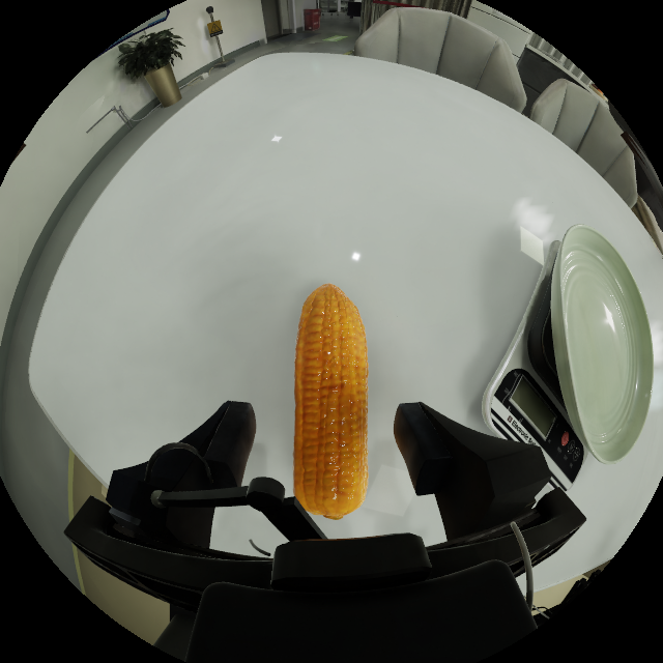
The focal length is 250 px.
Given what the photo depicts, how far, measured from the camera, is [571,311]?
0.403 feet

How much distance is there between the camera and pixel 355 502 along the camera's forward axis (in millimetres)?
104

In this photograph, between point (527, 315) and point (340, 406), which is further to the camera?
point (527, 315)

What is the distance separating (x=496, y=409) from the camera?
0.128 meters

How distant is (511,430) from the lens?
12.4 cm

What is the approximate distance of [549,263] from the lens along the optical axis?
0.499ft

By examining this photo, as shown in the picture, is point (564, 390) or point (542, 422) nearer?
point (564, 390)

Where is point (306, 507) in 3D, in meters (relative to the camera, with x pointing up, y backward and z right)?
(-0.090, -0.105, -0.013)

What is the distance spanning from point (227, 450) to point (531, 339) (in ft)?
0.605

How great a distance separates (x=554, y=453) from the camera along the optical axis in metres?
0.119

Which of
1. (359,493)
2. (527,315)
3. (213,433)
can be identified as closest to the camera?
(213,433)

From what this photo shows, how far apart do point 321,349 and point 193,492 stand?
0.291 ft

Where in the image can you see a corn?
(344, 427)

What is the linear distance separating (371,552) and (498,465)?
53 mm

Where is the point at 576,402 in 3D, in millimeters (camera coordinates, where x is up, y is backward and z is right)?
(-40, -87, 137)

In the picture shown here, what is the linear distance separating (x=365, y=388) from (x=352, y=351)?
0.020 metres

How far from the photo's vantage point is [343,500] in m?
0.101

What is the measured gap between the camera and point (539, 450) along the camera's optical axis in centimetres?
5.2

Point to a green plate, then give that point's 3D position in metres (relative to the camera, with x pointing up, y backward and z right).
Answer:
(598, 378), at (-0.037, -0.111, 0.208)
